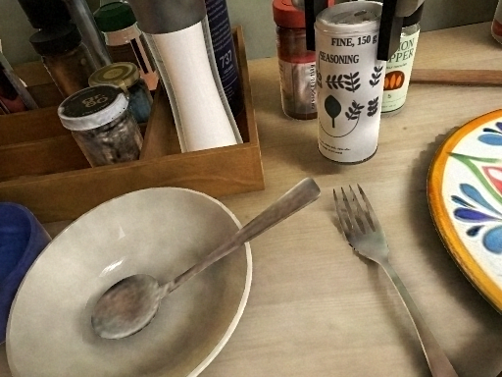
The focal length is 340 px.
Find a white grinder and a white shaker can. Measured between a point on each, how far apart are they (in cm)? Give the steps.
White grinder: pixel (188, 69), depth: about 25.2 cm
White shaker can: pixel (340, 36), depth: about 21.3 cm
Gap across the image: about 10.2 cm
Depth gap = 25.2 - 21.3 = 3.9 cm
Distance = sqrt(gap across the image^2 + depth gap^2) = sqrt(10.2^2 + 3.9^2) = 10.9 cm
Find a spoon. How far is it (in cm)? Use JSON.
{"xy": [109, 319], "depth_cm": 22.5}
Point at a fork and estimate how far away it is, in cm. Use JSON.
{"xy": [373, 246], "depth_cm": 24.8}
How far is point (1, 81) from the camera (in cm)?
37.2
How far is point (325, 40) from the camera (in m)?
0.223
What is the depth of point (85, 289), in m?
0.235
